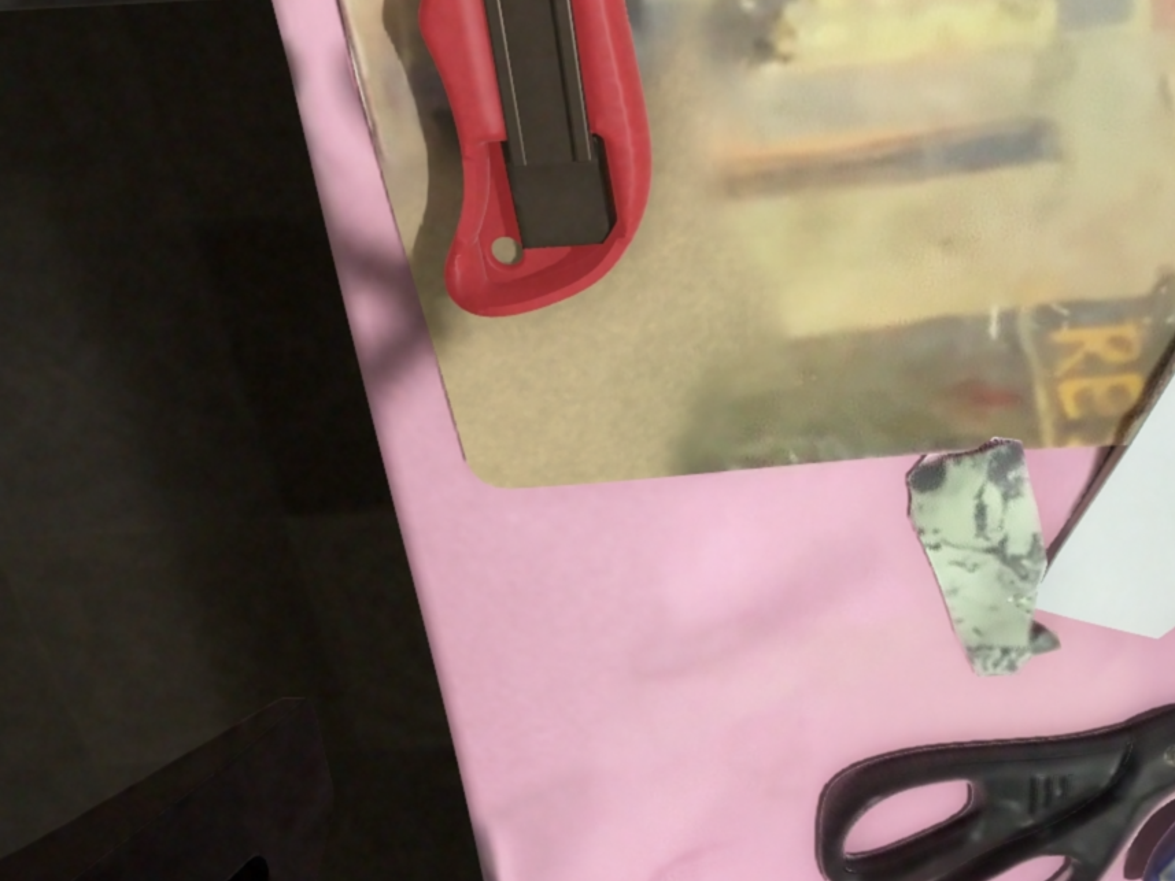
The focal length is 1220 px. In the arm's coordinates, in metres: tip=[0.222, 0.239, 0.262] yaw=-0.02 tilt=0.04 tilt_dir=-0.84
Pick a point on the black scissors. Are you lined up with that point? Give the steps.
Black scissors: pixel (1103, 817)
Spot straight below the gripper: (764, 190)
Offset right in the picture ≈ 0.094 m
Offset up in the picture ≈ -0.184 m
Picture right, in the arm's axes = (cos(yaw), sin(yaw)) = (cos(-0.02), sin(-0.02)) = (1.000, -0.020)
Picture up, in the arm's axes = (-sin(yaw), cos(yaw)) = (0.020, 1.000)
Move = offset right × picture right + offset up × picture up = 0.094 × (1.000, -0.020) + (-0.184) × (0.020, 1.000) = (0.090, -0.186) m
Target = tip + move = (0.222, 0.239) + (0.090, -0.186) = (0.312, 0.053) m
Length of the move = √(0.090² + (-0.186)²) = 0.207 m
Lined up (within 0.02 m)? 0.207 ≥ 0.02, so no
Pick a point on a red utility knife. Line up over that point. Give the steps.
Red utility knife: pixel (524, 137)
Spot straight below the gripper: (764, 190)
Offset right in the picture ≈ -0.047 m
Offset up in the picture ≈ 0.017 m
Picture right, in the arm's axes = (cos(yaw), sin(yaw)) = (cos(-0.02), sin(-0.02)) = (1.000, -0.020)
Picture up, in the arm's axes = (-sin(yaw), cos(yaw)) = (0.020, 1.000)
Move = offset right × picture right + offset up × picture up = -0.047 × (1.000, -0.020) + 0.017 × (0.020, 1.000) = (-0.047, 0.018) m
Target = tip + move = (0.222, 0.239) + (-0.047, 0.018) = (0.175, 0.257) m
Length of the move = √((-0.047)² + 0.018²) = 0.050 m
Lined up before the move (within 0.02 m)? 0.050 ≥ 0.02, so no
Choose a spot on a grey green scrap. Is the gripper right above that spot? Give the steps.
Grey green scrap: pixel (959, 495)
Spot straight below the gripper: (764, 190)
Offset right in the picture ≈ 0.047 m
Offset up in the picture ≈ -0.079 m
Picture right, in the arm's axes = (cos(yaw), sin(yaw)) = (cos(-0.02), sin(-0.02)) = (1.000, -0.020)
Picture up, in the arm's axes = (-sin(yaw), cos(yaw)) = (0.020, 1.000)
Move = offset right × picture right + offset up × picture up = 0.047 × (1.000, -0.020) + (-0.079) × (0.020, 1.000) = (0.045, -0.080) m
Target = tip + move = (0.222, 0.239) + (0.045, -0.080) = (0.267, 0.159) m
Length of the move = √(0.045² + (-0.080)²) = 0.092 m
Lined up (within 0.02 m)? 0.092 ≥ 0.02, so no
